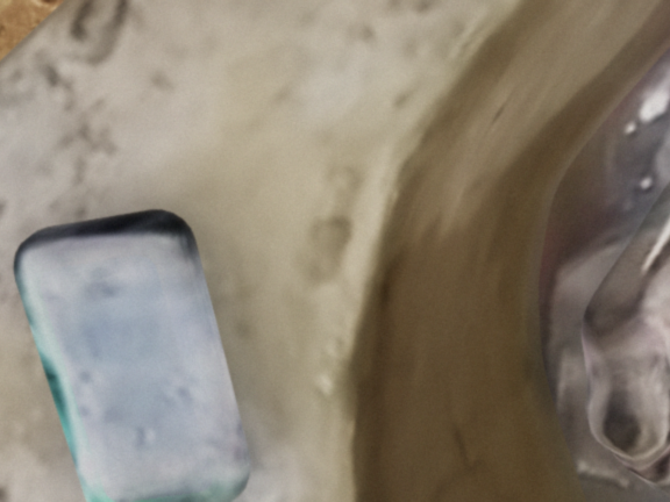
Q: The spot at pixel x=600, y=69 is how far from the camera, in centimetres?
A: Somewhere near 20.4 cm.
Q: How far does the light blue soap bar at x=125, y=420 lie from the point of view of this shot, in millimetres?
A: Roughly 175 mm from the viewpoint.
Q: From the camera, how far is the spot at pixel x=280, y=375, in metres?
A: Somewhere near 0.184 m.
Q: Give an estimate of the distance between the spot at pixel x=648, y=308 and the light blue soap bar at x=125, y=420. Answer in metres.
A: I get 0.136 m.
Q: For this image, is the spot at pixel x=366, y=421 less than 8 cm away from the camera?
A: No.
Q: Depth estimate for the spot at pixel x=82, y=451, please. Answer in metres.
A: I'd say 0.178 m.
